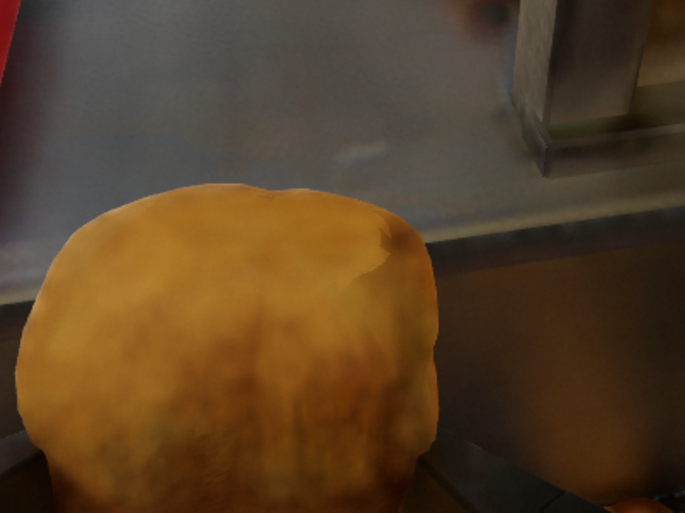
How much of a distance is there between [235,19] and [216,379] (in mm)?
234

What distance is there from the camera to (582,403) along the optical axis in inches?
11.43

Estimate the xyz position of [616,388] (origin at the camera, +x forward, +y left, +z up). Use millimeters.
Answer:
(288, -79, -38)

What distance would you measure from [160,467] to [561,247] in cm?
16.1

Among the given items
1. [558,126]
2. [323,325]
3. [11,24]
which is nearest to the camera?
[323,325]

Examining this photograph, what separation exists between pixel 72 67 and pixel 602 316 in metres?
0.17

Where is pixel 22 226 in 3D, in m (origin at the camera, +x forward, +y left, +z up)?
(0.241, 0.079, 0.007)

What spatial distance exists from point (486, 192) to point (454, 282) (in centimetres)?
2.4

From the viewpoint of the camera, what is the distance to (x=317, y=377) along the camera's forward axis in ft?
0.30

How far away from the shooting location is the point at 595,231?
239mm

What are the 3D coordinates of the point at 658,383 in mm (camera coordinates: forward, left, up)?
(290, -91, -37)

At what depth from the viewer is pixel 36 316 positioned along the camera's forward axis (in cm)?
10.0

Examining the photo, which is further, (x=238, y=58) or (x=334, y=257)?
(x=238, y=58)

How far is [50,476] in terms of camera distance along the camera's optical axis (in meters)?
0.11

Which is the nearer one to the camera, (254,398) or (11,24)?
(254,398)

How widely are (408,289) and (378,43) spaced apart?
0.21m

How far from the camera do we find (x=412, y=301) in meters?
0.10

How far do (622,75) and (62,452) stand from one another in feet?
0.60

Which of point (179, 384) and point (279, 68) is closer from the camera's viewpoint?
point (179, 384)

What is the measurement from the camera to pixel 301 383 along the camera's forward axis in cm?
9.3

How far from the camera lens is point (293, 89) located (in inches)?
11.03

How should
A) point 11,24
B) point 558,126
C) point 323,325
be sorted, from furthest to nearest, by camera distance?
point 11,24, point 558,126, point 323,325

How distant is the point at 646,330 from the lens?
0.27m
